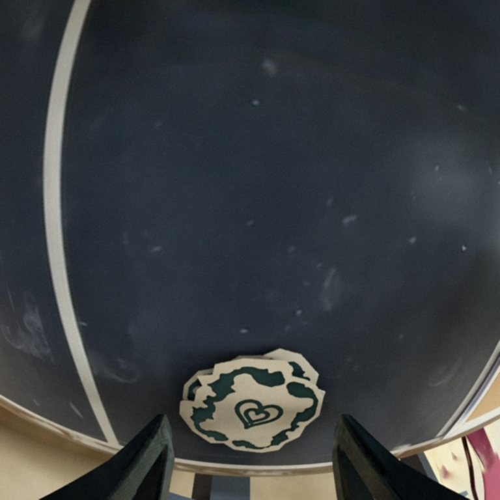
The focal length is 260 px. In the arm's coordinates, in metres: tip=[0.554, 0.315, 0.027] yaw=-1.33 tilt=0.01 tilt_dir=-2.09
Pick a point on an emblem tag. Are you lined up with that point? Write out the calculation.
Emblem tag: at (269, 411)
Going straight down, the gripper lands at: (251, 416)
Gap right in the image ≈ 0.007 m
Gap up in the image ≈ 0.003 m
Image right, in the arm's axes = (cos(yaw), sin(yaw)) = (cos(-1.33), sin(-1.33)) = (0.238, -0.971)
Image up, in the arm's axes = (-sin(yaw), cos(yaw)) = (0.971, 0.238)
Move = gap right * image right + gap up * image up = 0.007 * (0.238, -0.971) + 0.003 * (0.971, 0.238) = (0.005, -0.006) m
Target = tip + move = (0.554, 0.315) + (0.005, -0.006) = (0.559, 0.309) m
Length of the move = sqrt(0.005^2 + (-0.006)^2) = 0.008 m
Lined up (within 0.02 m)? 0.008 < 0.02, so yes
